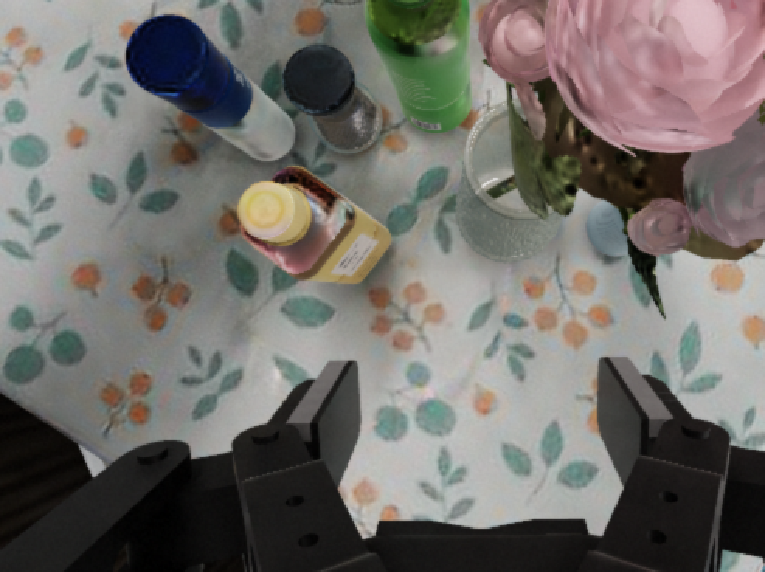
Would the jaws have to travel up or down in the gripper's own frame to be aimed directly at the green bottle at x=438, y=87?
Go up.
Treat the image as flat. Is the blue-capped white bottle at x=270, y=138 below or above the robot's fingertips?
In the image, the blue-capped white bottle at x=270, y=138 is above the robot's fingertips.
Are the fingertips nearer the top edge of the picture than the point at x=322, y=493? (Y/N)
Y.
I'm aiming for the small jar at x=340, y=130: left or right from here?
I'd say left.
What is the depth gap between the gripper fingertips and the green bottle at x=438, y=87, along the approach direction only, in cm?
Approximately 25.4 centimeters.
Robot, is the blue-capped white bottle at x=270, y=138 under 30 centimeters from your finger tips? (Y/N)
N
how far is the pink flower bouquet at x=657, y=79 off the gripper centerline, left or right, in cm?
My estimate is 4.8 centimeters to the right.
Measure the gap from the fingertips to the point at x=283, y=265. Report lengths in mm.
211 millimeters from the fingertips.
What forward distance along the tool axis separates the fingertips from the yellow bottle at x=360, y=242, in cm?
23.3 centimeters.
